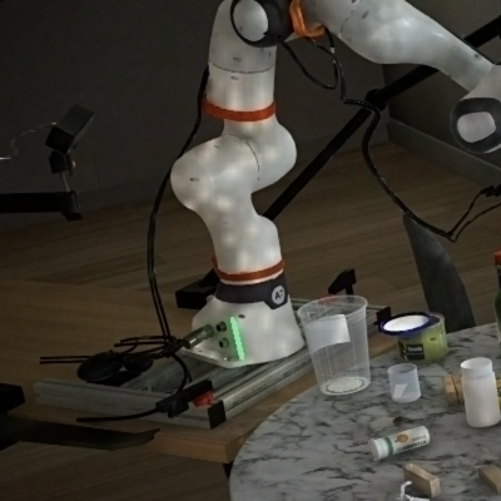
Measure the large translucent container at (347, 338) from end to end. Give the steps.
Actual size ≈ 16.6 cm
Opposite edges: (331, 296), (336, 394)
Size in pixels = √((336 - 331)² + (394 - 296)²) = 98 px
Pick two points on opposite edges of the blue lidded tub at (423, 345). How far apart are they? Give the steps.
Actual size ≈ 8.2 cm
Opposite edges: (397, 340), (445, 334)
Size in pixels = √((445 - 397)² + (340 - 334)²) = 48 px
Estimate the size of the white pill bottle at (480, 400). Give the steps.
Actual size ≈ 8.1 cm
Opposite edges: (477, 375), (485, 426)
Size in pixels = √((485 - 477)² + (426 - 375)²) = 52 px
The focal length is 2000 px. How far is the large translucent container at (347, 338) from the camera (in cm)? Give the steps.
Distance from the camera = focal length · actual size / size in pixels = 2000 · 16.6 / 98 = 338.8 cm
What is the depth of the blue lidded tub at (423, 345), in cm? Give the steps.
Distance from the camera = focal length · actual size / size in pixels = 2000 · 8.2 / 48 = 341.7 cm
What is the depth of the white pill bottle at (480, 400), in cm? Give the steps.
Distance from the camera = focal length · actual size / size in pixels = 2000 · 8.1 / 52 = 311.5 cm
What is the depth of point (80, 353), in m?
3.745
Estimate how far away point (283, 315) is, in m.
3.437
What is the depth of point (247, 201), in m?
3.346
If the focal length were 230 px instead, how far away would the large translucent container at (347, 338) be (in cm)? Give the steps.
Distance from the camera = focal length · actual size / size in pixels = 230 · 16.6 / 98 = 39.0 cm
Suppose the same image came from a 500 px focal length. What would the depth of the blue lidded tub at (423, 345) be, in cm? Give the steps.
Distance from the camera = focal length · actual size / size in pixels = 500 · 8.2 / 48 = 85.4 cm
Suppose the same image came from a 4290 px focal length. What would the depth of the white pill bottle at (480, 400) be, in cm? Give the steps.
Distance from the camera = focal length · actual size / size in pixels = 4290 · 8.1 / 52 = 668.2 cm
